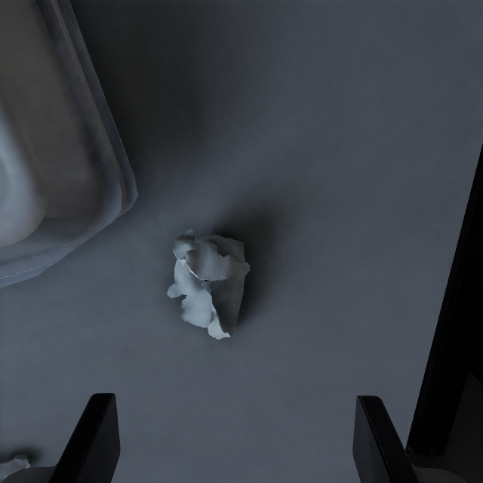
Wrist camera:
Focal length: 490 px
- side shift to align with the point at (220, 386) (centimeters; count left as positive): 1.0
- Image up/down needed from the gripper axis for the point at (396, 133): up
- sideways offset of the point at (396, 133) from fingertips (centimeters; positive means left): -7.5
- fingertip-to-point at (94, 118) lateral offset (centimeters; use signs: + is left): 5.5
- TCP to the point at (220, 386) along tool axis (centimeters): 10.3
